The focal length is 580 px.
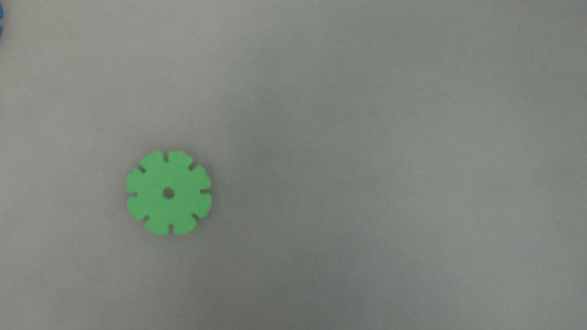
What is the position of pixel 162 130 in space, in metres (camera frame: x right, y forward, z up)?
(-0.050, 0.218, 0.013)

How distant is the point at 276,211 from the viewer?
0.223 meters

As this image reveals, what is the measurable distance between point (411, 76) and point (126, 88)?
0.352 ft

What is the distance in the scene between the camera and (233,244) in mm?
225

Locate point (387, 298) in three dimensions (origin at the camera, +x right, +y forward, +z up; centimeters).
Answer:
(3.6, 22.8, -5.2)

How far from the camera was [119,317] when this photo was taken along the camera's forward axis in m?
0.230

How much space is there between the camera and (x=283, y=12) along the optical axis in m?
0.211

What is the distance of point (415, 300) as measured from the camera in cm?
22.9

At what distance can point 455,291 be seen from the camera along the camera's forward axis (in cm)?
22.8

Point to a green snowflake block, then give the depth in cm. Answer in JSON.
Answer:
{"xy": [153, 183], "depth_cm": 21.9}

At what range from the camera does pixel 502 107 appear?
216mm

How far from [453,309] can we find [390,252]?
0.033 m

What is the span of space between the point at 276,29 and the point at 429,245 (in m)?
0.101

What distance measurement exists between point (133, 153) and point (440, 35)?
0.123 m

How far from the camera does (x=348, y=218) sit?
0.223 m
